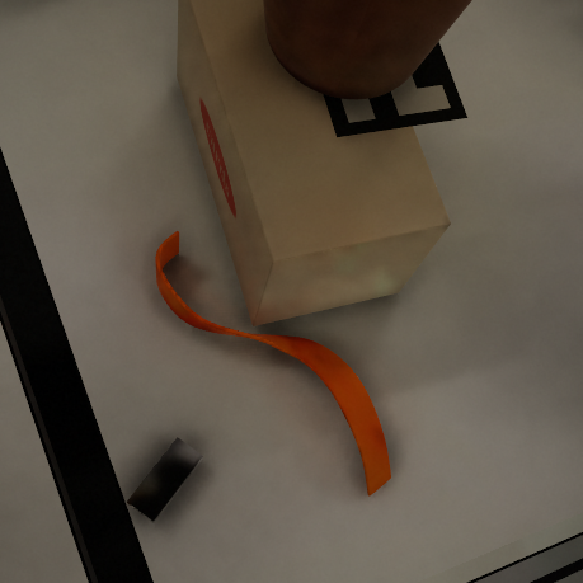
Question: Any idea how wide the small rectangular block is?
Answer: 0.5 inches

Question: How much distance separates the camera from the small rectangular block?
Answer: 11.0 inches

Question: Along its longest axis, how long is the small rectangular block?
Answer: 1.3 inches

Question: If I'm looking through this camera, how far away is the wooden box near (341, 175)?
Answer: 10.3 inches

